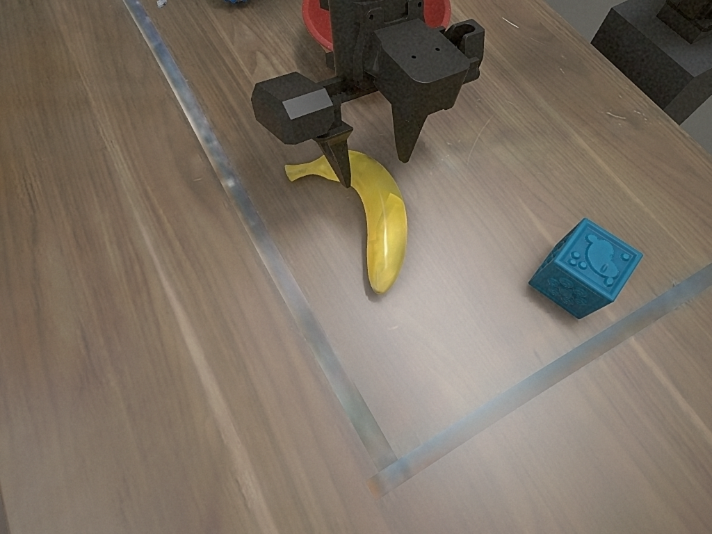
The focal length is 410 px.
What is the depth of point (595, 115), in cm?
46.3
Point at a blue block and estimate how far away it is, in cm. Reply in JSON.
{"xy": [589, 275], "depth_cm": 33.1}
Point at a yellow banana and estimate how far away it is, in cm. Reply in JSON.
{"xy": [389, 254], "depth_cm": 36.1}
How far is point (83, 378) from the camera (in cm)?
35.2
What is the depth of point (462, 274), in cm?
38.9
